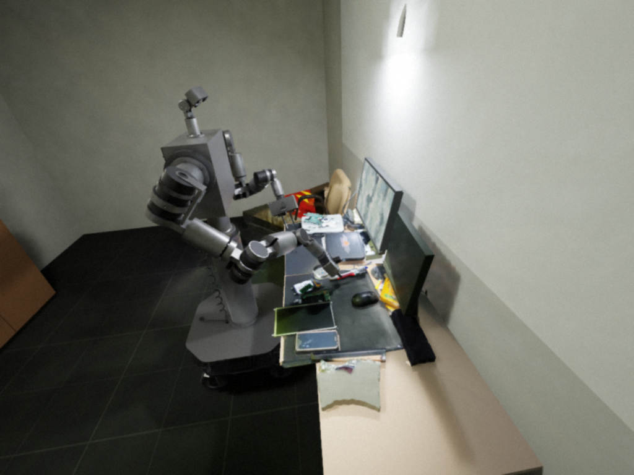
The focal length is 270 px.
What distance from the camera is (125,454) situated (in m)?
1.397

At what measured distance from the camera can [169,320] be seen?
7.101ft

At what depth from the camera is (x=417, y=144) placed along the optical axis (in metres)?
1.102

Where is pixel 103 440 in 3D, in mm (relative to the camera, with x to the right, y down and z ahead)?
(-1139, 1086, 1457)

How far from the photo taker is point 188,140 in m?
1.049

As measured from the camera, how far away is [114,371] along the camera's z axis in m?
1.806

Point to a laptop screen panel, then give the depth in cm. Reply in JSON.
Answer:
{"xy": [295, 323], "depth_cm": 109.0}

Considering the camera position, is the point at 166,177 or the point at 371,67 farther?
the point at 371,67

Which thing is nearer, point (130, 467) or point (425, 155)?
point (425, 155)

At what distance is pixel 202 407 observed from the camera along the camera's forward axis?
1.574m

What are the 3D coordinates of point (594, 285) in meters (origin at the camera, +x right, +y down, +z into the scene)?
(0.514, 0.089, 0.505)

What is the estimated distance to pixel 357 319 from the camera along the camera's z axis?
43.26 inches

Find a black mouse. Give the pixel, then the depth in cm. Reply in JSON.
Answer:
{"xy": [366, 299], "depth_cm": 114.7}

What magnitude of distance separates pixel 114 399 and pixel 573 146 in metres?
2.341

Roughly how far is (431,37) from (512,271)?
80.3 centimetres

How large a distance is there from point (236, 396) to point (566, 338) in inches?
63.81

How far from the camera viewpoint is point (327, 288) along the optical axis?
1265 millimetres

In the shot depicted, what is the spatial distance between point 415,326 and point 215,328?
113.2 cm

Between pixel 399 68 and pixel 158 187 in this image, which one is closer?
pixel 158 187
